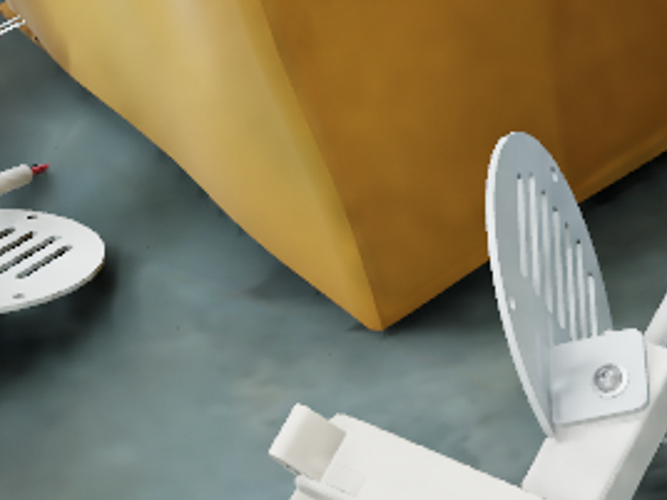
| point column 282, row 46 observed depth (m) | 0.454 |
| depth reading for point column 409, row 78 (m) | 0.475 |
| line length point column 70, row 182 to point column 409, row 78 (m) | 0.164 |
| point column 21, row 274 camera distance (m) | 0.541 |
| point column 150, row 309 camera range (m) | 0.544 |
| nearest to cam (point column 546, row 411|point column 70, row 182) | point column 546, row 411 |
